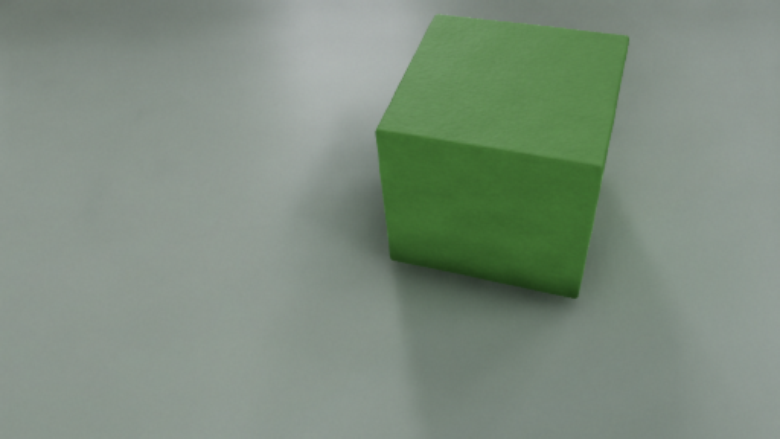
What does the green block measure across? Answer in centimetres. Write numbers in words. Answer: Three centimetres.
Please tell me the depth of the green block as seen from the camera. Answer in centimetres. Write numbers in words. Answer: Eleven centimetres.
